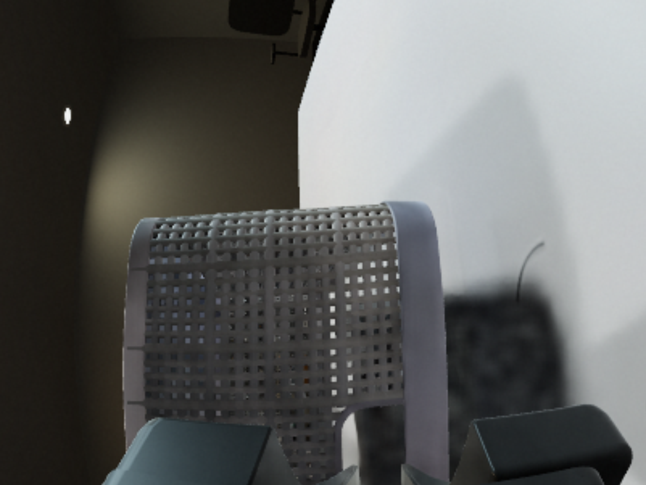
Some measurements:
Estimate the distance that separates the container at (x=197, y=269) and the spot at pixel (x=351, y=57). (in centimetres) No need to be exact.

40 cm

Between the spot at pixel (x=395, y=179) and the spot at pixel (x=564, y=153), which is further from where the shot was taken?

The spot at pixel (x=395, y=179)

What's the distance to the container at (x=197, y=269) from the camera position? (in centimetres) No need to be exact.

15 cm

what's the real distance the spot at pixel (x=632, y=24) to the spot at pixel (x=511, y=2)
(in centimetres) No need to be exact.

8 cm

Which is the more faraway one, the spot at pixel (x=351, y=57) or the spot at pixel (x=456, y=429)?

The spot at pixel (x=351, y=57)

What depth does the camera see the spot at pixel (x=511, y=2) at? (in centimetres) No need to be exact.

16 cm

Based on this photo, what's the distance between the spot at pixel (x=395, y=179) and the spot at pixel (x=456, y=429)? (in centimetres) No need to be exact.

20 cm

